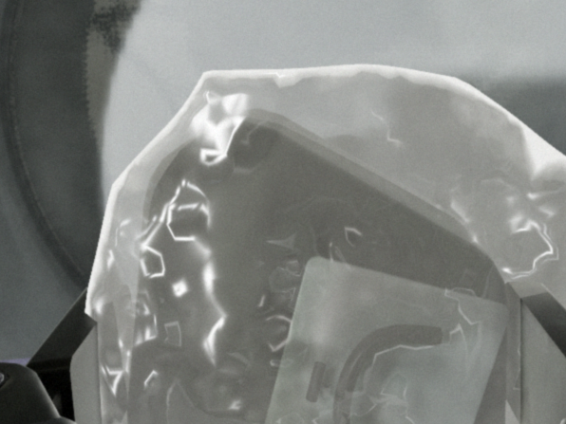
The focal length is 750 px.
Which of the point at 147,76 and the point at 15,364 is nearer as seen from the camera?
the point at 15,364

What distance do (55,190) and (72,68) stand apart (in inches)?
1.40

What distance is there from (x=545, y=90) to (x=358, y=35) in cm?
5.5

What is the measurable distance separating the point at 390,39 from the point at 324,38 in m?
0.018

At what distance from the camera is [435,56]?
206 mm

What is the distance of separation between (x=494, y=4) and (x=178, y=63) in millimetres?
89

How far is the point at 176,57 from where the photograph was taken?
210 mm

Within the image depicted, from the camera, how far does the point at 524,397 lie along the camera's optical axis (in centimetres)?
12.3

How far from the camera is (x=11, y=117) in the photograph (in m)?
0.216

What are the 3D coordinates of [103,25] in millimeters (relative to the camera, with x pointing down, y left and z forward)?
(-52, 50, 209)

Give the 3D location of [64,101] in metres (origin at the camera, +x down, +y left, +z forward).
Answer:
(-0.031, 0.062, 0.215)

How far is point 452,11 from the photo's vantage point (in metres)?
0.203

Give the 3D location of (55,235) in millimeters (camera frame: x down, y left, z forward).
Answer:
(7, 67, 224)

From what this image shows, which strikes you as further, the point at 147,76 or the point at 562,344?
the point at 147,76

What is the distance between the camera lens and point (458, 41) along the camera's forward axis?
0.672ft

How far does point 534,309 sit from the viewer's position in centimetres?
12.0

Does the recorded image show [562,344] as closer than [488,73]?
Yes

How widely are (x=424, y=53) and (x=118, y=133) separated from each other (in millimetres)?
90

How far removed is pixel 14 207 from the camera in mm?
218

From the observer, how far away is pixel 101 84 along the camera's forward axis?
213 millimetres
